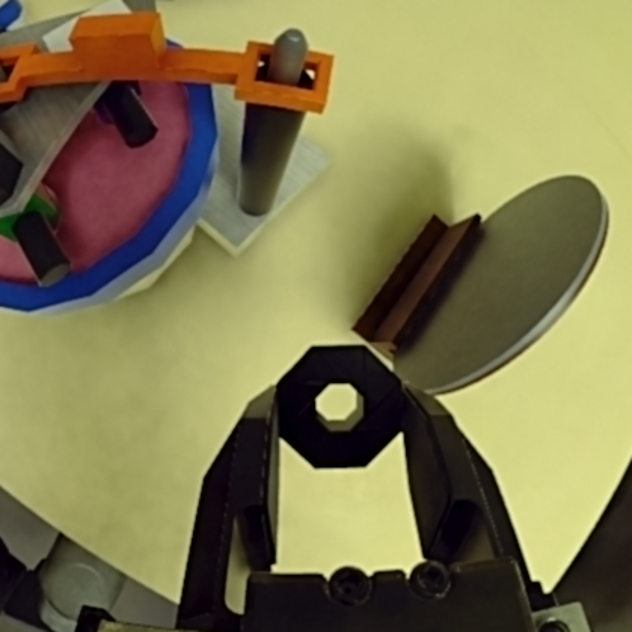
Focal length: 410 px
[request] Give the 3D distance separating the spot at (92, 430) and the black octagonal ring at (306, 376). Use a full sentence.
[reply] The vector from the spot at (92, 430) to the black octagonal ring at (306, 376) has a length of 0.188m.
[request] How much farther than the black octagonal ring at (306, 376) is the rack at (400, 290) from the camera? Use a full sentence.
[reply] Behind the black octagonal ring at (306, 376), at a greater camera distance, sits the rack at (400, 290), by 0.159m.
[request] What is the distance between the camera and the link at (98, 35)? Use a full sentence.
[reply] The range from the camera to the link at (98, 35) is 0.088m.
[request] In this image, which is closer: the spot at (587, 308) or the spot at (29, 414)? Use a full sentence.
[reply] When the spot at (587, 308) and the spot at (29, 414) are compared by distance to the camera, the closer is the spot at (29, 414).
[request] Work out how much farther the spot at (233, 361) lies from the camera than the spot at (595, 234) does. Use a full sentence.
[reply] The additional distance from the camera to the spot at (233, 361), beyond the spot at (595, 234), is 0.116m.
